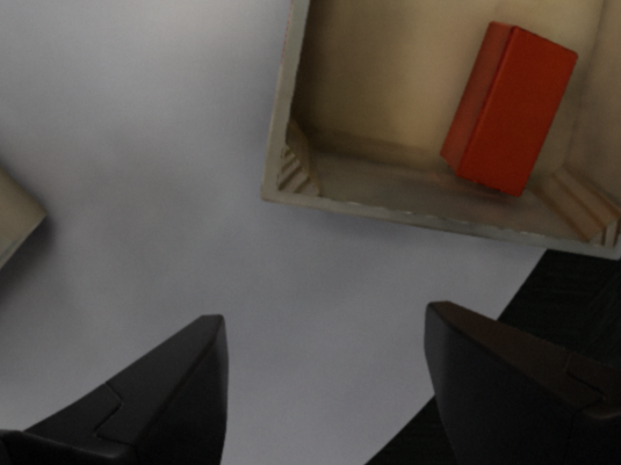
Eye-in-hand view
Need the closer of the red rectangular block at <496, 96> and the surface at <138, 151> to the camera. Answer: The red rectangular block at <496, 96>
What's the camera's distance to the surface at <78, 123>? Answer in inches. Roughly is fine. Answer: About 9 inches
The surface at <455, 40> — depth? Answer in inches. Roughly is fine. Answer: About 9 inches
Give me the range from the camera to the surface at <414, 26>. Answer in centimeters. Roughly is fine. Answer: About 23 centimeters
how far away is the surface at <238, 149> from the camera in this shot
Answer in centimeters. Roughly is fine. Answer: About 25 centimeters
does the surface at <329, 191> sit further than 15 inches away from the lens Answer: No
